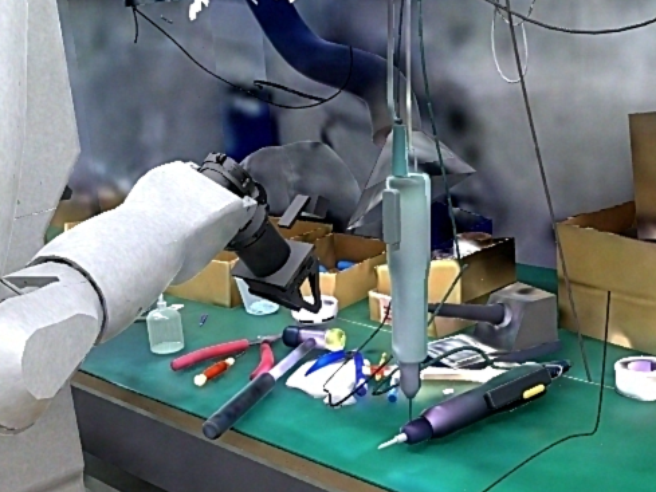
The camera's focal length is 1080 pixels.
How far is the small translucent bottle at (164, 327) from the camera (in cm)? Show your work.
Real size ~ 5.9 cm
Opposite edges: (162, 309), (168, 353)
Size in the image = sqrt((168 - 162)**2 + (353 - 309)**2) = 44 px
Depth = focal length * real size / size in the image = 1080 * 5.9 / 44 = 144.8 cm
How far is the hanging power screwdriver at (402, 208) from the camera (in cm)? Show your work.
Real size ~ 4.5 cm
Opposite edges: (382, 208), (430, 208)
Size in the image = 430 - 382 = 48 px
Depth = focal length * real size / size in the image = 1080 * 4.5 / 48 = 101.2 cm
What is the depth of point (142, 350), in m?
1.47
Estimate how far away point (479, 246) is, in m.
1.47
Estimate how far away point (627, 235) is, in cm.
144.3
